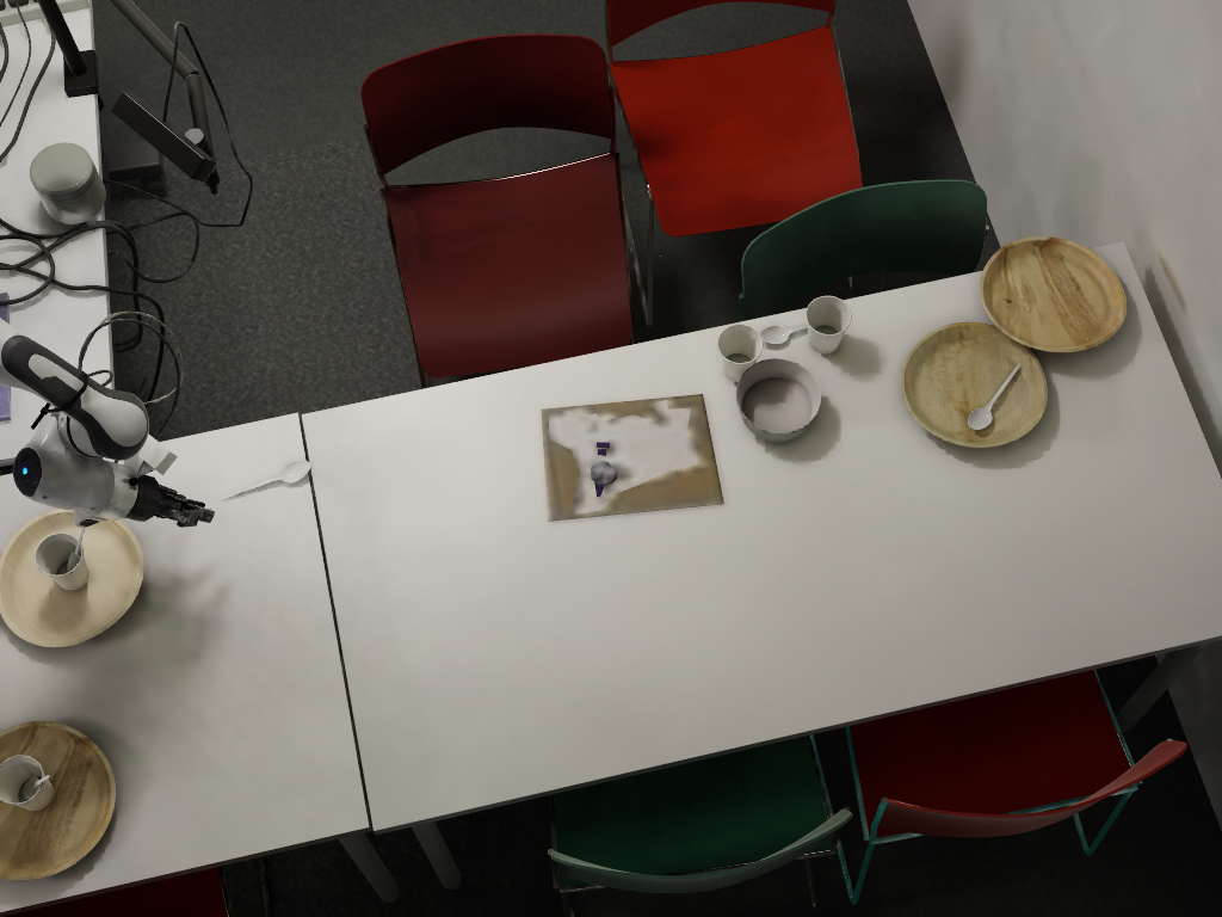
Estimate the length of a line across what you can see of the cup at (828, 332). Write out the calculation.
Actual size ≈ 10.3 cm
Edges: (828, 296), (828, 353)
Apparent size = 353 - 296 = 57 px
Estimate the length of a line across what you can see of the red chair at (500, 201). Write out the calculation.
Actual size ≈ 48.7 cm
Edges: (388, 226), (621, 176)
Apparent size = √((621 - 388)² + (226 - 176)²) = 238 px
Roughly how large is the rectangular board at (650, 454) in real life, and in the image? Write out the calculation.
Actual size ≈ 29.1 cm
Edges: (544, 465), (713, 448)
Apparent size = √((713 - 544)² + (465 - 448)²) = 170 px
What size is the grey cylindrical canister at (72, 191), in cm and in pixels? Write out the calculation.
Actual size ≈ 14.6 cm
Edges: (49, 145), (86, 220)
Apparent size = √((86 - 49)² + (220 - 145)²) = 84 px
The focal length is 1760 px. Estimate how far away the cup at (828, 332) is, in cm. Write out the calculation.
Depth = focal length · actual size / apparent size = 1760 · 10.3 / 57 = 318.0 cm
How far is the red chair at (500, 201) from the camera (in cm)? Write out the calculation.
Depth = focal length · actual size / apparent size = 1760 · 48.7 / 238 = 360.1 cm
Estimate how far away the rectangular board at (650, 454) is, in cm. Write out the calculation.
Depth = focal length · actual size / apparent size = 1760 · 29.1 / 170 = 301.3 cm
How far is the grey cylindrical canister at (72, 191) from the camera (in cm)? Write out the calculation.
Depth = focal length · actual size / apparent size = 1760 · 14.6 / 84 = 305.9 cm
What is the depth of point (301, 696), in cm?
284.9
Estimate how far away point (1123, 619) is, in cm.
287.8
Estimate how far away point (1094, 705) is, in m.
3.133
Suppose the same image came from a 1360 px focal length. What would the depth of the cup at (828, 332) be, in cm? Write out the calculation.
Depth = focal length · actual size / apparent size = 1360 · 10.3 / 57 = 245.8 cm
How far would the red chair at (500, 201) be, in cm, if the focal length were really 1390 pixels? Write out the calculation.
Depth = focal length · actual size / apparent size = 1390 · 48.7 / 238 = 284.4 cm
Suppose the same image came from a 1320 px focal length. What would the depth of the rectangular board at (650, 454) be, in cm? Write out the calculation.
Depth = focal length · actual size / apparent size = 1320 · 29.1 / 170 = 226.0 cm
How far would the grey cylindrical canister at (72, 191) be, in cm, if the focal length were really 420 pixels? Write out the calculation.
Depth = focal length · actual size / apparent size = 420 · 14.6 / 84 = 73.0 cm
